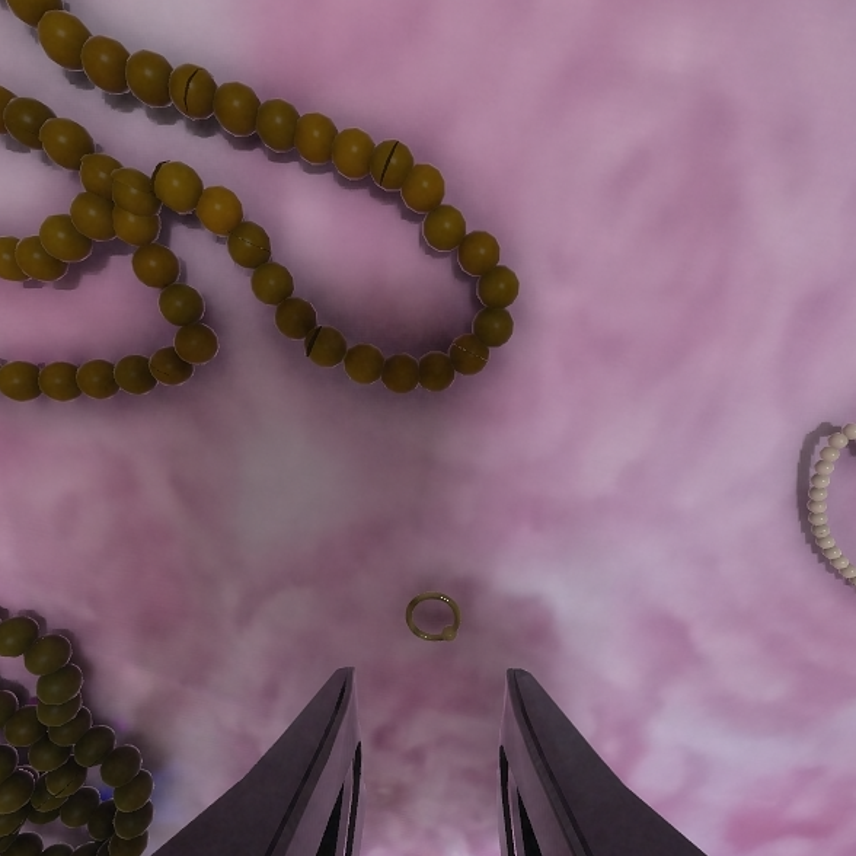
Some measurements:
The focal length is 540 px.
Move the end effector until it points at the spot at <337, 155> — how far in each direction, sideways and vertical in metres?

Roughly 0.015 m to the left and 0.090 m up.

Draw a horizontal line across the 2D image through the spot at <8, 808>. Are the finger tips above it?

Yes.

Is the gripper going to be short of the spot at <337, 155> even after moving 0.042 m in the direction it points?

no

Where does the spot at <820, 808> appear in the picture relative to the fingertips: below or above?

In the picture, the spot at <820, 808> is below the fingertips.

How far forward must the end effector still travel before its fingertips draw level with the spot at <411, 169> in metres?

0.023 m from the fingertips.

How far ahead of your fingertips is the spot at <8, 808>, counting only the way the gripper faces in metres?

0.010 m or so.

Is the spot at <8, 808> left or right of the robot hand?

I'm going with left.

